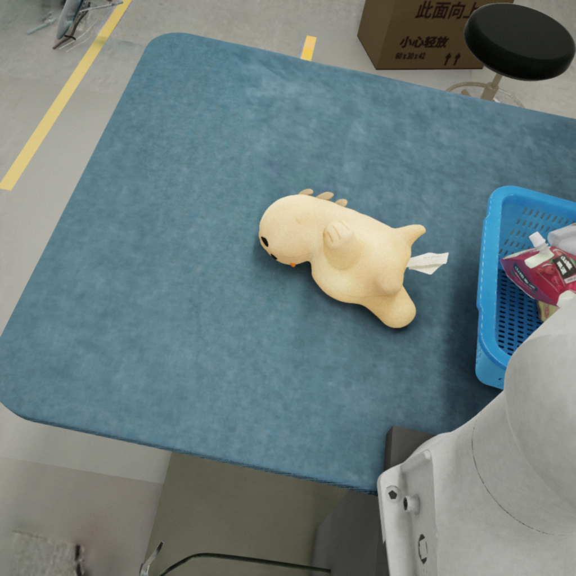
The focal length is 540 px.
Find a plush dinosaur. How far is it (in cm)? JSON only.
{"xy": [364, 272], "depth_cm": 62.0}
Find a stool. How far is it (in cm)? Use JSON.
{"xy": [547, 54], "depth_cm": 169.3}
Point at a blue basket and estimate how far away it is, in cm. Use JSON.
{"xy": [510, 204], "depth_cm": 68.3}
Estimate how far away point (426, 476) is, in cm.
47.8
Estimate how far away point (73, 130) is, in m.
1.848
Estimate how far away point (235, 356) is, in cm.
61.9
